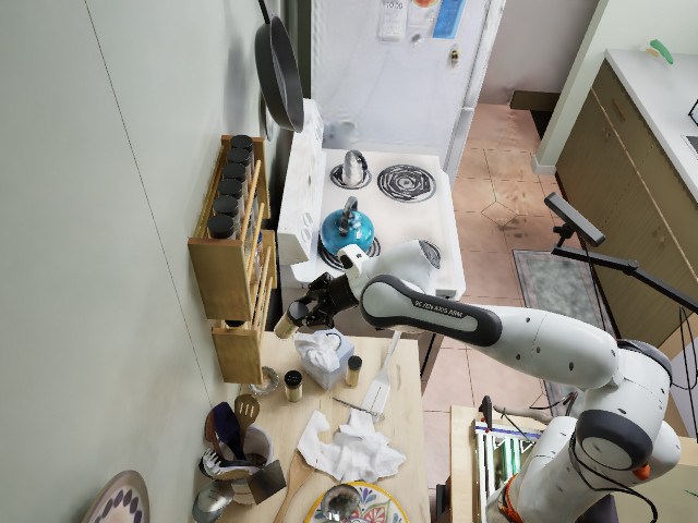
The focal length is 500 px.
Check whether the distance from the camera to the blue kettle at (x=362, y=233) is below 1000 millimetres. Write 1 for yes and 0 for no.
0

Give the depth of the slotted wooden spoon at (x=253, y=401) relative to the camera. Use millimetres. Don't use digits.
One thousand one hundred sixty-nine millimetres

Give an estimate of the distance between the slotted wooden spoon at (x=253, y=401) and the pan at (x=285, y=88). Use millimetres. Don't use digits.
Seven hundred eighty-nine millimetres

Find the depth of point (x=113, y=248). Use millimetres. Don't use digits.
Five hundred ninety-four millimetres

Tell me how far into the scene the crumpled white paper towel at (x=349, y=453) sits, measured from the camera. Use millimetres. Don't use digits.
One thousand three hundred fifty-two millimetres

